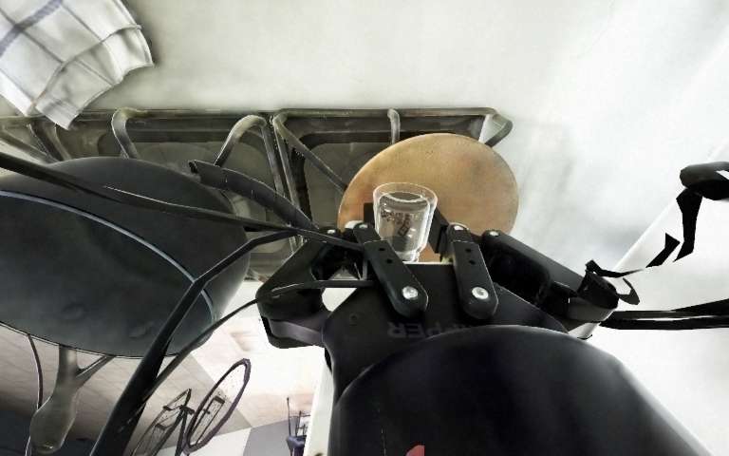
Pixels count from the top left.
Please verify whether the lens is less than 60 mm from point (529, 305). Answer in JSON. Answer: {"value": false}
please estimate depth for point (87, 368)
Measure in millimetres. Answer in JSON. Answer: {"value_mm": 194}
What is the distance between the camera and the burner grate at (395, 137), in millimetres? Answer in JSON. Answer: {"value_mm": 176}
How far into the scene is point (644, 146), counting from the camera, in millimetres? Answer in JSON. Answer: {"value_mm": 155}
